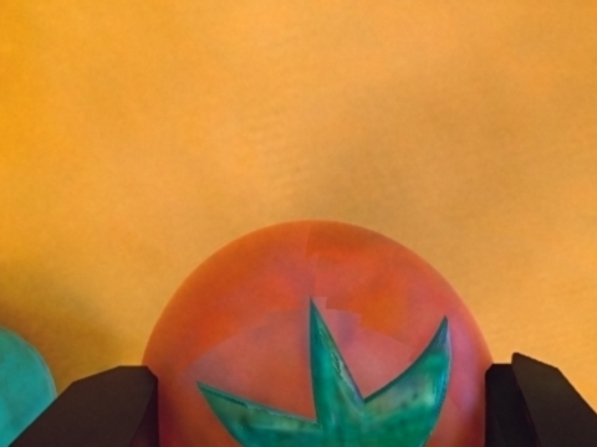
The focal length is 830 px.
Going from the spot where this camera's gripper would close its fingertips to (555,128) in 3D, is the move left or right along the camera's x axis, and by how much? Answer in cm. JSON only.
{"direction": "right", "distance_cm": 5.4}

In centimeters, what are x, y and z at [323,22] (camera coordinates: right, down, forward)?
(0.6, -4.3, 17.9)

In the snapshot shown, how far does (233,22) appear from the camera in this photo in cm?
17.9

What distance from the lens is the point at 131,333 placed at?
8.24 inches

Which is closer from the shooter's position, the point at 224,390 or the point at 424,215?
the point at 224,390

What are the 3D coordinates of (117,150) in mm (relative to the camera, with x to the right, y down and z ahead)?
(-41, -17, 191)

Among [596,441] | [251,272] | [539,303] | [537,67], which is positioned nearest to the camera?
[596,441]

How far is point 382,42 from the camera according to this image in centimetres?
18.0

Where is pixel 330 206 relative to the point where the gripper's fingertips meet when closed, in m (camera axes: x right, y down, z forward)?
(0.004, -0.034, 0.061)

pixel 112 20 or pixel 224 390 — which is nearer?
pixel 224 390

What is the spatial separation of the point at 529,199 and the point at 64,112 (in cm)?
10.8

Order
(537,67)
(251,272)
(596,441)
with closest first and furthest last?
(596,441) → (251,272) → (537,67)

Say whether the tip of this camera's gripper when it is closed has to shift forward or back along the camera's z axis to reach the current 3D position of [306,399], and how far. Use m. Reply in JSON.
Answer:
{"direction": "back", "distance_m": 0.020}

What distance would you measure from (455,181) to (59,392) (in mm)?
115

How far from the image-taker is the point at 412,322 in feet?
0.382

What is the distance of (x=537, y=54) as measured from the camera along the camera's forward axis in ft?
0.587

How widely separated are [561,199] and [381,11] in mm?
61

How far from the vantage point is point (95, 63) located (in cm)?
18.4

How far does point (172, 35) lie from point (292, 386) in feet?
0.315

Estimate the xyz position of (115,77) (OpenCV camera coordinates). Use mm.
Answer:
(-40, -32, 185)

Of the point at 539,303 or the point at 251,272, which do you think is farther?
the point at 539,303

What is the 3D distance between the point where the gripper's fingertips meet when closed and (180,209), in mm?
78

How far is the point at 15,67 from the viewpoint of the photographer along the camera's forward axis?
0.608 feet

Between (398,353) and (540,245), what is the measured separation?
94 mm

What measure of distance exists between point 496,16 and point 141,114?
0.266ft

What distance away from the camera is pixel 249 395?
0.115 m

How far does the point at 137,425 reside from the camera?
112mm
